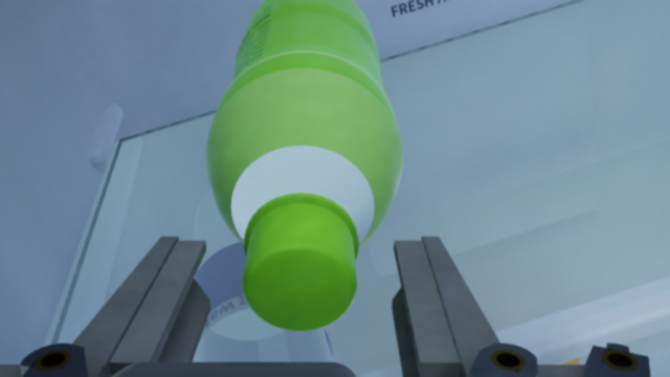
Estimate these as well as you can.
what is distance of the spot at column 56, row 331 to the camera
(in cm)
23.6cm.
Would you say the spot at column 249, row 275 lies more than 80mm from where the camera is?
yes
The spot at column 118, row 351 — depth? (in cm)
About 12.3cm.
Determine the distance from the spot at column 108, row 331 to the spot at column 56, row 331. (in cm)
Approximately 12.6cm.
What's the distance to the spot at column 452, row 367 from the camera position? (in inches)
About 4.7in from the camera.
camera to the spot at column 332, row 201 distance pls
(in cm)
It's roughly 17.8cm from the lens.
